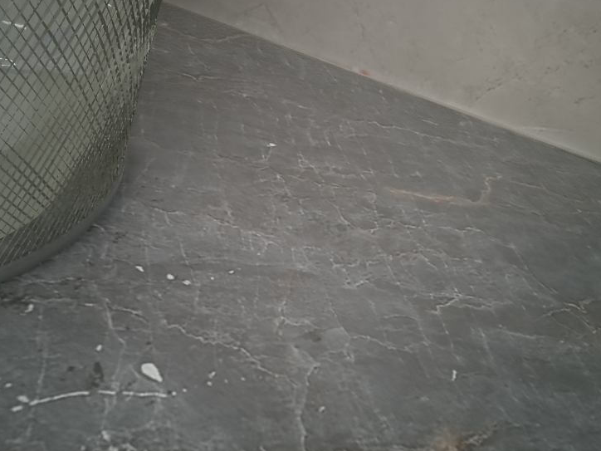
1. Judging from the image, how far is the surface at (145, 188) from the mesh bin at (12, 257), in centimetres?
approx. 8.1 cm
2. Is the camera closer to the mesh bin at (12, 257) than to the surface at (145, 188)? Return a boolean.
true
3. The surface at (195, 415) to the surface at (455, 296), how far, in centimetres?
approx. 15.7 cm
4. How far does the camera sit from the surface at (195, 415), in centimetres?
approx. 18.1 cm
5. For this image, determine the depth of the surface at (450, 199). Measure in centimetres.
approx. 34.7 cm
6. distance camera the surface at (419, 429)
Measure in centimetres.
approx. 20.6 cm
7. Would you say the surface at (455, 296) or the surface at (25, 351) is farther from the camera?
the surface at (455, 296)
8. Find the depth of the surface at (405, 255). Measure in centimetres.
approx. 28.6 cm
